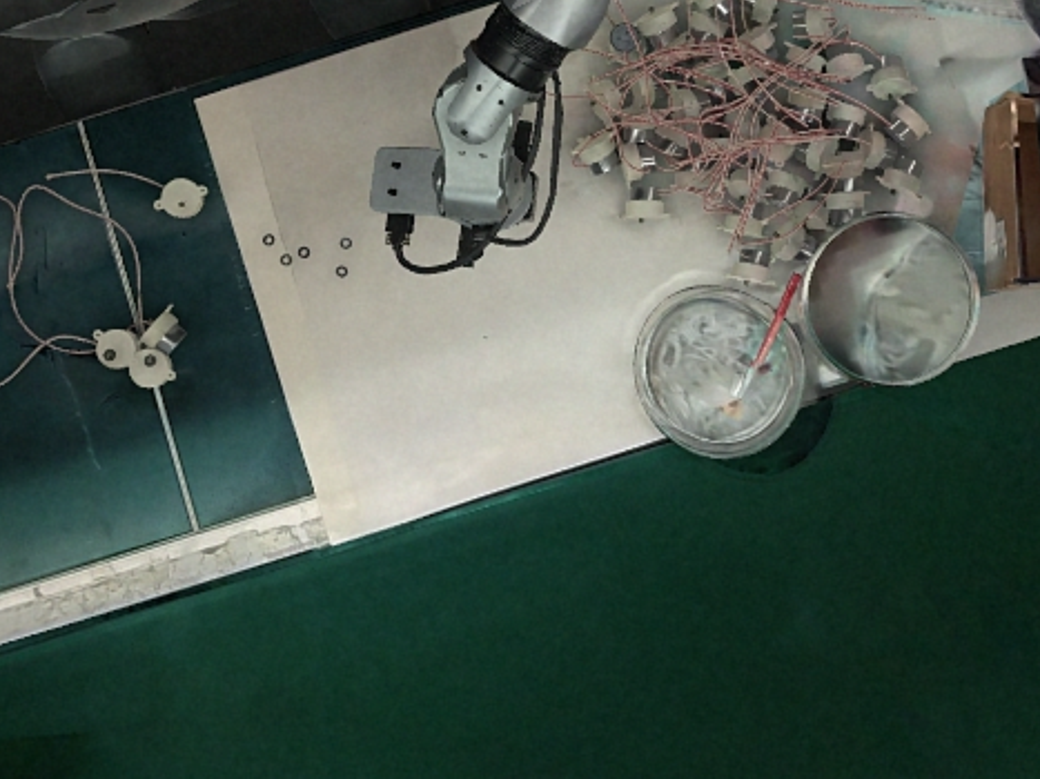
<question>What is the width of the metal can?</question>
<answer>I'd put it at 0.13m.</answer>
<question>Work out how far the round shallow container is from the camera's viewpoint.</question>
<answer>I'd estimate 1.33m.</answer>
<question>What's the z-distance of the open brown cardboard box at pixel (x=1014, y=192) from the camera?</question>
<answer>About 1.25m from the camera.</answer>
